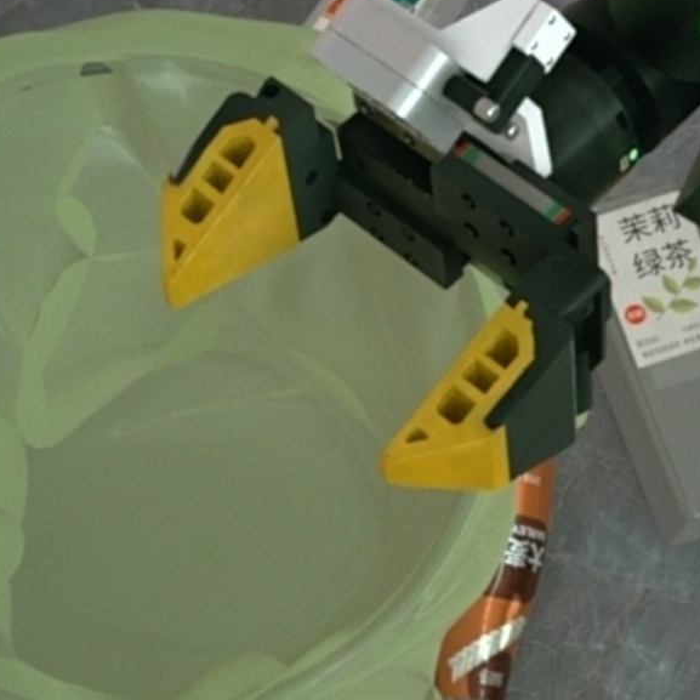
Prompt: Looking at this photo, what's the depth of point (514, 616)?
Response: about 1.038 m

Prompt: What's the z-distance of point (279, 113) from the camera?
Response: about 0.732 m

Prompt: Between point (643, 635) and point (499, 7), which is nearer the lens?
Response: point (499, 7)

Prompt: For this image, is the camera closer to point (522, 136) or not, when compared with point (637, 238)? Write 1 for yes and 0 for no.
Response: 1

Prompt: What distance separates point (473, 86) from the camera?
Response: about 0.656 m

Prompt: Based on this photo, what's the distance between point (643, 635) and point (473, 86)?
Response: about 0.487 m

